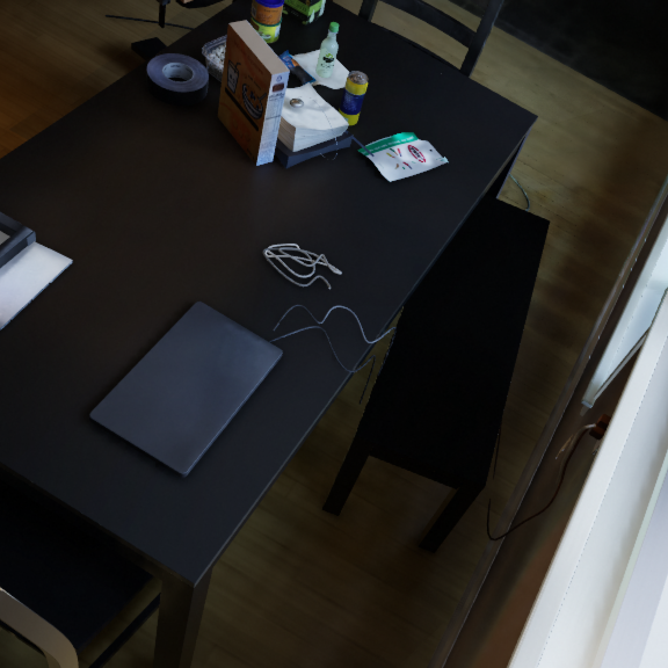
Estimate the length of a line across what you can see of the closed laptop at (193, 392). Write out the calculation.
Real span ≈ 22.3 cm
Opposite edges: (146, 354), (229, 420)
Span in pixels = sqrt((229 - 146)^2 + (420 - 354)^2) = 106 px
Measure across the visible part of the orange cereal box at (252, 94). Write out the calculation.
Real span ≈ 29.7 cm
Opposite edges: (246, 152), (260, 36)
Span in pixels = sqrt((260 - 246)^2 + (152 - 36)^2) = 117 px
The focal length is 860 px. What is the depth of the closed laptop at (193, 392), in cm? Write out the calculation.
Distance from the camera = focal length * real span / span in pixels = 860 * 22.3 / 106 = 180.9 cm
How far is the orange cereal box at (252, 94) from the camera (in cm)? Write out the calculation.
Distance from the camera = focal length * real span / span in pixels = 860 * 29.7 / 117 = 218.3 cm
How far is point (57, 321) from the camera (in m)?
1.74
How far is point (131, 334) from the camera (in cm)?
177.2
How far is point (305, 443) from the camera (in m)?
2.58
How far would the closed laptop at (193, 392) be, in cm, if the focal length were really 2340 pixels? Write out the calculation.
Distance from the camera = focal length * real span / span in pixels = 2340 * 22.3 / 106 = 492.3 cm
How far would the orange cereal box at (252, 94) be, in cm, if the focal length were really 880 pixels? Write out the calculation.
Distance from the camera = focal length * real span / span in pixels = 880 * 29.7 / 117 = 223.4 cm
